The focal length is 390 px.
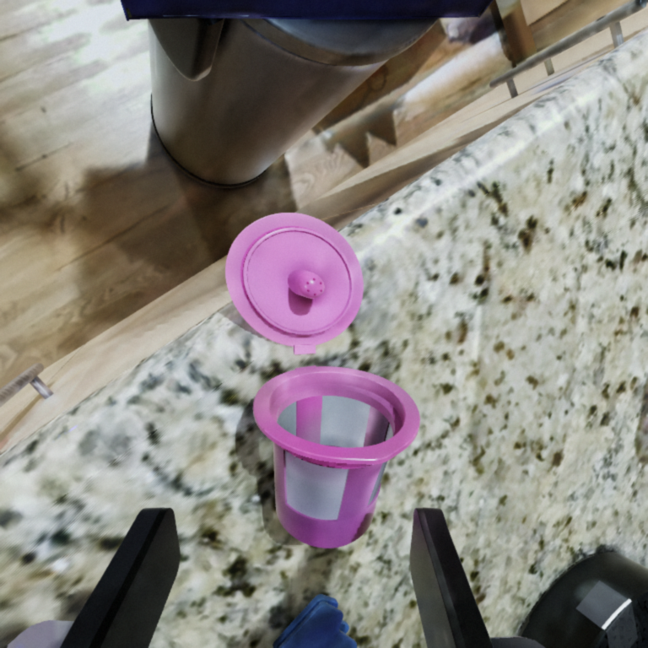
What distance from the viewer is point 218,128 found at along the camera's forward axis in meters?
0.572

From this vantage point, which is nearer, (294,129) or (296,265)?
(296,265)

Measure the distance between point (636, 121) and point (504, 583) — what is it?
0.832ft

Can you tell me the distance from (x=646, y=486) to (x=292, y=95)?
47.1 cm

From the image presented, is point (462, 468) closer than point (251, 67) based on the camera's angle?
Yes

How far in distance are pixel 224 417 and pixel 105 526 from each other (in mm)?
51

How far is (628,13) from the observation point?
1.350 feet

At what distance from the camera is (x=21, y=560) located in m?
0.120

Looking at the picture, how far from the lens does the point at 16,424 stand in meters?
0.349

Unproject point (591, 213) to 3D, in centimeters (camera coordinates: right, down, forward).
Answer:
(13.6, -5.6, 19.6)

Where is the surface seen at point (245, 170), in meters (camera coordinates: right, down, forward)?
(-0.161, -0.313, 0.792)

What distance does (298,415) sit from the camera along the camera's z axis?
0.142m

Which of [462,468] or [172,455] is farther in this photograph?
[462,468]

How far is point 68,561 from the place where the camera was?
0.410 ft

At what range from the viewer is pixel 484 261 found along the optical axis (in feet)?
0.571

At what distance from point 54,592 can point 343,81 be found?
0.459m

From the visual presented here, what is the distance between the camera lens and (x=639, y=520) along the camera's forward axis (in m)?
0.255
